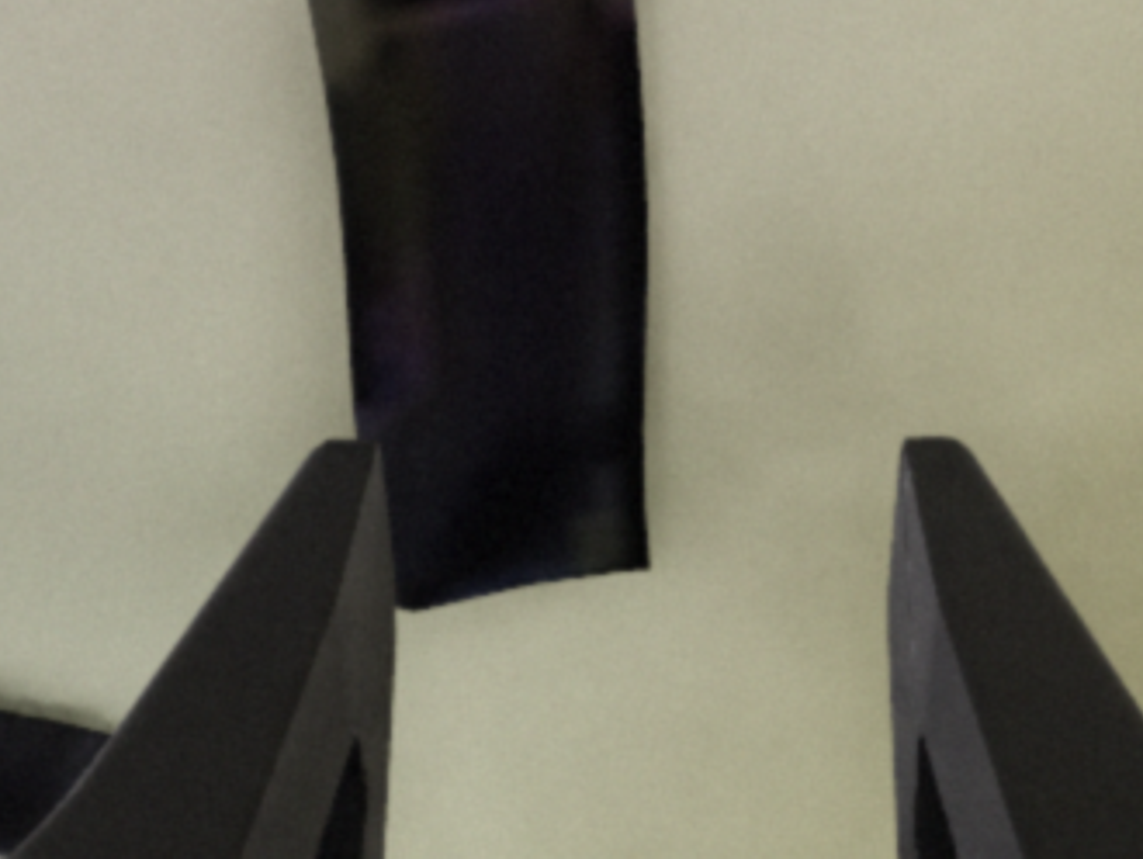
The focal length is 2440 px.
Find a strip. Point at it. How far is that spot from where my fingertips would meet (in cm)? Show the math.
Where the fingertips would meet: at (641, 518), depth: about 12.9 cm
Strip: at (545, 237), depth: about 12.8 cm
Ahead = object depth - fingertip depth = 12.8 - 12.9 = -0.1 cm
Right of the fingertips: about -0.5 cm
Down from the fingertips: about -1.5 cm
Straight-line distance = sqrt(ahead^2 + right^2 + down^2) = sqrt((-0.1)^2 + (-0.5)^2 + (-1.5)^2) = 1.6 cm
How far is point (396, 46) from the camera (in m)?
0.117
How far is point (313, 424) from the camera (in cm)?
14.0
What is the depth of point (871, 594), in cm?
15.0
